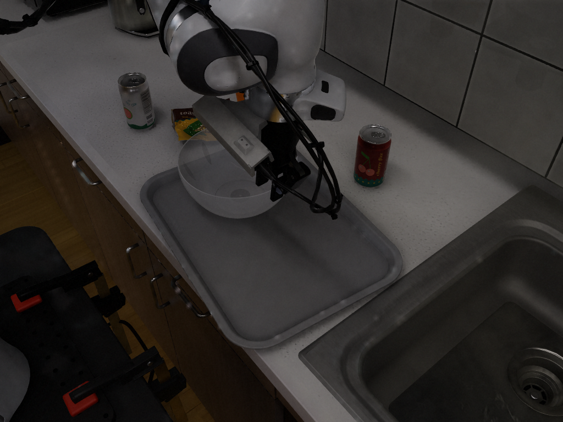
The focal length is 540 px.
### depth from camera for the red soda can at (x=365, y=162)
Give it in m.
~0.924 m

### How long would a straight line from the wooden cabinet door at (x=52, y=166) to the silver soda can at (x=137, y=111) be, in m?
~0.761 m

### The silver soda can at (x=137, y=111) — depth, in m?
~1.054 m

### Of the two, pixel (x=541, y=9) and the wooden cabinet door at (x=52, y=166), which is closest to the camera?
pixel (x=541, y=9)

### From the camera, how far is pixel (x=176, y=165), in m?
~1.016 m

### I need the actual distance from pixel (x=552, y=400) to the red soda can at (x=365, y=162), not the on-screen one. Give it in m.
~0.484 m

